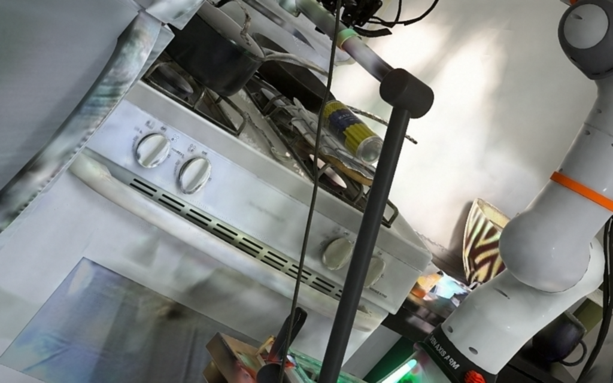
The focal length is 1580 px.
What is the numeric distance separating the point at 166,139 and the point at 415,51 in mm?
1287

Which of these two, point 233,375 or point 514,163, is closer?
point 233,375

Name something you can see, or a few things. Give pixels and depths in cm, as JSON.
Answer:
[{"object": "grate", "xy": [187, 105], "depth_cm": 246.5}, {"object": "black mug", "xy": [572, 330], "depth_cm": 367.8}, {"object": "burner knob", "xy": [152, 149], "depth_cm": 238.1}, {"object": "black pot", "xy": [225, 73], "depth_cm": 247.0}]

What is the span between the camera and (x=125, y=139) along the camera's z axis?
2.37 m

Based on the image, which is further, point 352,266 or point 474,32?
point 474,32

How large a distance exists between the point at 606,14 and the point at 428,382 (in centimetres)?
59.6

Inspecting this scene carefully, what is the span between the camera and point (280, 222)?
102.00 inches

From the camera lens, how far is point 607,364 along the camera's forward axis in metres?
4.11

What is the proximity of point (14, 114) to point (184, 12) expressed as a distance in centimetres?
27.1

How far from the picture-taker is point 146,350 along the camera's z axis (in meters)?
2.61

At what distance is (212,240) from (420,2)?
1.20 metres

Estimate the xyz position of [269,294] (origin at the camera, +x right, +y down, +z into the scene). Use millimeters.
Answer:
(-62, 174, 2658)

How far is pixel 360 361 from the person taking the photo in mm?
4079

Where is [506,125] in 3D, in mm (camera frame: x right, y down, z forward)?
(483, -160, 3815)

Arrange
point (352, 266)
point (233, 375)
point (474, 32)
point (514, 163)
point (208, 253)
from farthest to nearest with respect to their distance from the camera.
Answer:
point (514, 163) → point (474, 32) → point (208, 253) → point (233, 375) → point (352, 266)

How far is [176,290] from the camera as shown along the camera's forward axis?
2.57m

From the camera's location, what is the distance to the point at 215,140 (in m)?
2.45

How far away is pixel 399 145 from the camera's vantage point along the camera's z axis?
2.04 m
